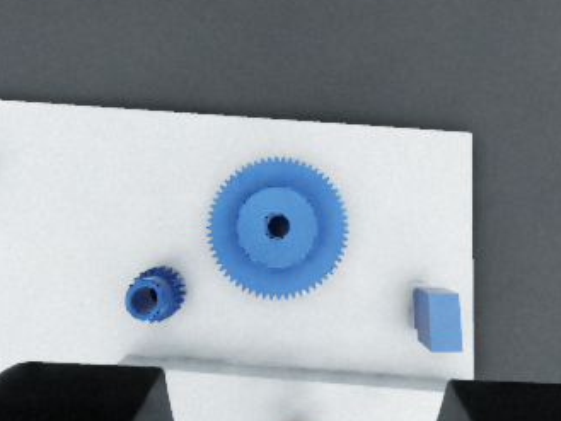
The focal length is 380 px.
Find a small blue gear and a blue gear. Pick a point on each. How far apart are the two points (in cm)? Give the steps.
Small blue gear: at (164, 283), depth ≈ 15.9 cm
Blue gear: at (318, 241), depth ≈ 16.6 cm
Difference in the image plane ≈ 6.7 cm
Depth difference = 16.6 - 15.9 = 0.7 cm
Straight-line distance = sqrt(difference in the image plane^2 + depth difference^2) = sqrt(6.7^2 + 0.7^2) = 6.7 cm
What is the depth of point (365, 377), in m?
0.16
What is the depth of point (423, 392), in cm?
15.1
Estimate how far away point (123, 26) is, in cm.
20.3
